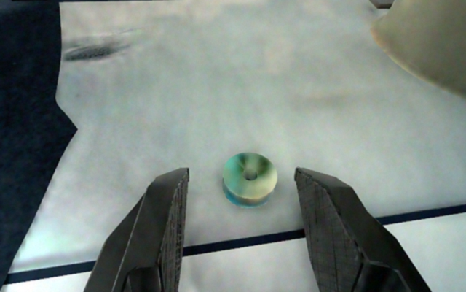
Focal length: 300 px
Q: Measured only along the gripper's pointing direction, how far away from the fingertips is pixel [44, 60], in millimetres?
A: 71 millimetres
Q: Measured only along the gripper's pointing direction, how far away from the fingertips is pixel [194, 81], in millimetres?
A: 63 millimetres
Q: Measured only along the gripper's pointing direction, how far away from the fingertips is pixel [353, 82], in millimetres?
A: 67 millimetres
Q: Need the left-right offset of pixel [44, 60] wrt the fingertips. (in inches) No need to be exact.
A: left: 4 inches
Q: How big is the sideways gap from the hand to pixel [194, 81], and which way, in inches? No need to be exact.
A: left: 1 inch
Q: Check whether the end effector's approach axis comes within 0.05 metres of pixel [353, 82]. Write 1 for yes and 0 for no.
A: 0
